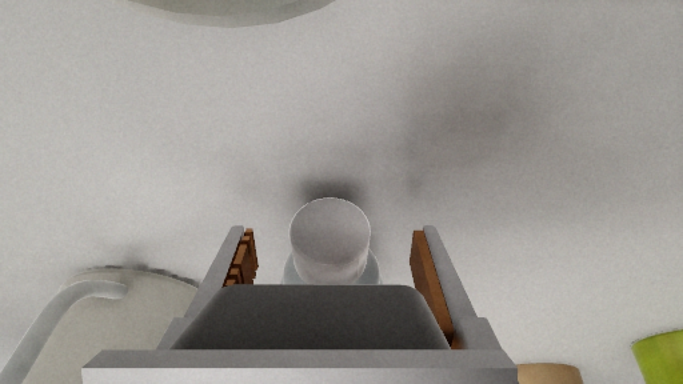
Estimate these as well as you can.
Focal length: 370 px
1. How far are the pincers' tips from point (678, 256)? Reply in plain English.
About 6.7 inches.
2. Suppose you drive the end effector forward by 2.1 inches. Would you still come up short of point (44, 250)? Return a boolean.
False
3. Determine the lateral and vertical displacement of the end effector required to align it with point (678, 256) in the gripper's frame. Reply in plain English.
It's 6.4 inches to the right and 1.5 inches down in the gripper's frame.
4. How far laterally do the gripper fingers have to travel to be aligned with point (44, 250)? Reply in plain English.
That's 5.2 inches to the left.
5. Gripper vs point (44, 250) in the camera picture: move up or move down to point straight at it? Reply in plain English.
Go down.
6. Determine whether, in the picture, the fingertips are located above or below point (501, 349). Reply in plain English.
The fingertips appear above point (501, 349) in the picture.
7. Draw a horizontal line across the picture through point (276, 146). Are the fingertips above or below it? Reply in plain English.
In the picture, the fingertips are below point (276, 146).
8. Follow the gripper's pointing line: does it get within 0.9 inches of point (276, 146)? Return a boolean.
False
